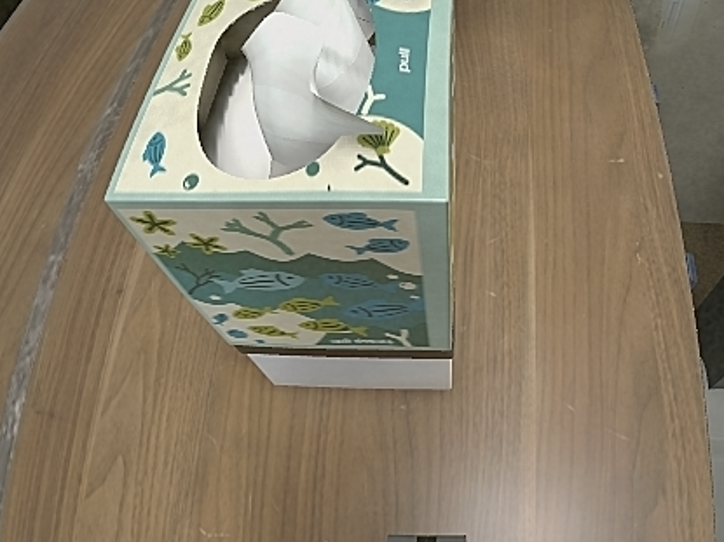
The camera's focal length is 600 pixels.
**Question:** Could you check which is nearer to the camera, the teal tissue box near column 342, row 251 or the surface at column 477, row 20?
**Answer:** Looking at the teal tissue box near column 342, row 251 and the surface at column 477, row 20, what sits nearer the lens is the teal tissue box near column 342, row 251.

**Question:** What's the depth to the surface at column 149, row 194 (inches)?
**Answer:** From where the picture was taken, the surface at column 149, row 194 is about 7.1 inches away.

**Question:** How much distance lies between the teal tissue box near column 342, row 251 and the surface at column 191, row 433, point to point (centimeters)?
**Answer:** The estimated distance from the surface at column 191, row 433 to the teal tissue box near column 342, row 251 is 21.9 centimeters.

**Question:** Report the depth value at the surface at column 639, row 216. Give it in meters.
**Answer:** The camera is separated from the surface at column 639, row 216 by 0.391 meters.

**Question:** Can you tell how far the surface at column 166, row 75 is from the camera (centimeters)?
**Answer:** The camera sees the surface at column 166, row 75 at a depth of 20.8 centimeters.

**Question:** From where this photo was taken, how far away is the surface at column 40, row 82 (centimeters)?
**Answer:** The surface at column 40, row 82 has a depth from the camera of 55.3 centimeters.

